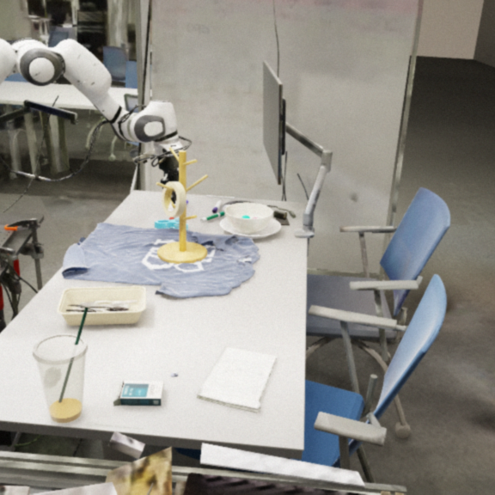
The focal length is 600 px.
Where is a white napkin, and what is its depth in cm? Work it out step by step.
Location: (247, 382)
Edges: (210, 369), (266, 385)
Apparent span = sqrt((266 - 210)^2 + (385 - 369)^2) = 58 px
Physical span ≈ 13.8 cm
Distance = focal length * physical span / apparent span = 600 * 13.8 / 58 = 142.8 cm
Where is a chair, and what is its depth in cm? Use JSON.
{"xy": [326, 439], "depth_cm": 163.0}
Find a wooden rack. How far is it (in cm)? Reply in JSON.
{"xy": [169, 250], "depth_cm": 199.7}
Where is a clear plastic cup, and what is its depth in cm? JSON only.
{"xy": [69, 400], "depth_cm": 118.2}
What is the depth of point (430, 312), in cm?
153.0
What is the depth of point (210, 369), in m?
1.393
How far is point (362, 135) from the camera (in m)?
3.015
